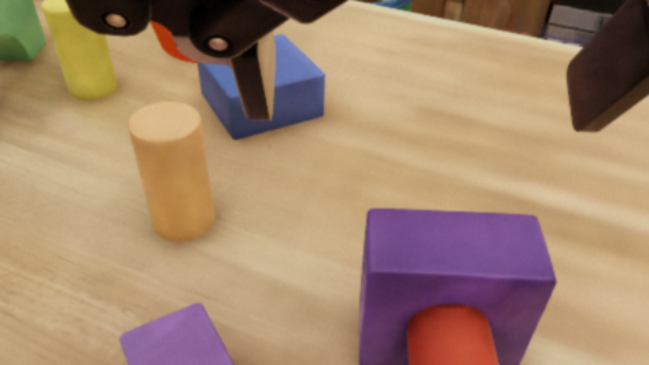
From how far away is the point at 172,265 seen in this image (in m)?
0.314

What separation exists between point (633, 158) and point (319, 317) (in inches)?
10.72

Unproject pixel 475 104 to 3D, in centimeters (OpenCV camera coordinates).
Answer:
(12.5, -6.4, 45.1)

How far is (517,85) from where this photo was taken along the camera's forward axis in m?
0.476

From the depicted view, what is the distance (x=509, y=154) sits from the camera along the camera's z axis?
1.316 feet

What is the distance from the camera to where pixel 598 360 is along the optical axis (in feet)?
0.898

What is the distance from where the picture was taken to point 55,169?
0.376 metres

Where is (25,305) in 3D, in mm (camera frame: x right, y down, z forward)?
(-161, 66, 290)

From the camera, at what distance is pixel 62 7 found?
396 mm

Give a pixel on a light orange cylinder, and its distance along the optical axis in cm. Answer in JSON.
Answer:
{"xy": [163, 143], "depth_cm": 27.8}

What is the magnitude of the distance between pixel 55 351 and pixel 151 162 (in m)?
0.106

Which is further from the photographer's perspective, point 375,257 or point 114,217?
point 114,217

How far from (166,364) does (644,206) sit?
0.316 m

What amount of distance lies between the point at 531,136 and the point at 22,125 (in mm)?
390

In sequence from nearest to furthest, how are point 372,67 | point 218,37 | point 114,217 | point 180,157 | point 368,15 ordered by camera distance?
point 218,37 < point 180,157 < point 114,217 < point 372,67 < point 368,15

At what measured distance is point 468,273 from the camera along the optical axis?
8.46 inches

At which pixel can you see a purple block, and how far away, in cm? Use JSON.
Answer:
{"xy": [472, 260], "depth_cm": 22.0}

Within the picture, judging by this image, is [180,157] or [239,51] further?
[180,157]

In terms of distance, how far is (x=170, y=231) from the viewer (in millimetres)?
320
